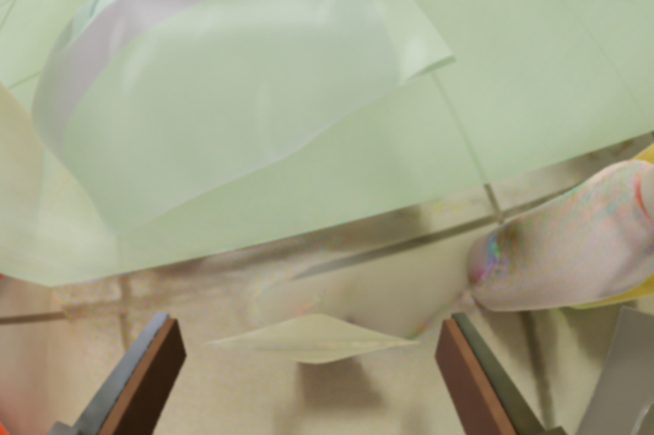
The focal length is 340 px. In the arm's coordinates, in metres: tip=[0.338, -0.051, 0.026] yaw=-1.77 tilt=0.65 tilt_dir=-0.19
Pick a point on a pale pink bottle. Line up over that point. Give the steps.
Pale pink bottle: at (612, 213)
Going straight down, the gripper lands at: (314, 331)
Offset right in the image ≈ 0.123 m
Offset up in the image ≈ 0.036 m
Image right, in the arm's axes = (cos(yaw), sin(yaw)) = (cos(-1.77), sin(-1.77)) = (-0.198, -0.980)
Image up, in the arm's axes = (-sin(yaw), cos(yaw)) = (0.980, -0.198)
Move = offset right × image right + offset up × image up = 0.123 × (-0.198, -0.980) + 0.036 × (0.980, -0.198) = (0.011, -0.128) m
New position = tip + move = (0.338, -0.051) + (0.011, -0.128) = (0.349, -0.179) m
Distance to move = √(0.011² + (-0.128)²) = 0.128 m
Already lined up (within 0.02 m)? 0.128 ≥ 0.02, so no
